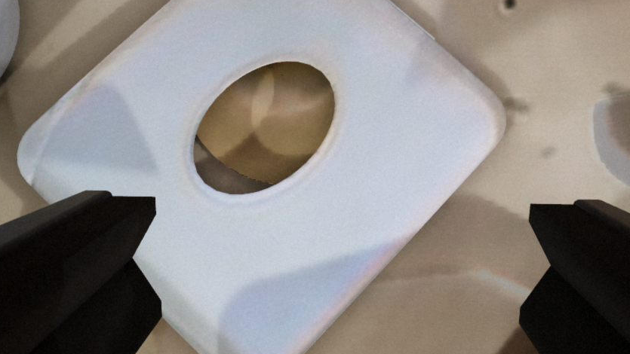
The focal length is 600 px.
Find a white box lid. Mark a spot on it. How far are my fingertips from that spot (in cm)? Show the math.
Where the fingertips would meet: at (341, 249), depth ≈ 10.9 cm
White box lid: at (136, 101), depth ≈ 19.7 cm
Ahead = object depth - fingertip depth = 19.7 - 10.9 = 8.8 cm
Right of the fingertips ≈ -6.8 cm
Down from the fingertips ≈ -4.3 cm
Total distance = √(ahead² + right² + down²) = √(8.8² + (-6.8)² + (-4.3)²) = 11.9 cm
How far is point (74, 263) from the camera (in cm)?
6.9
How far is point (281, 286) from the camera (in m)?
0.187
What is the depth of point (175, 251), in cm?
18.7
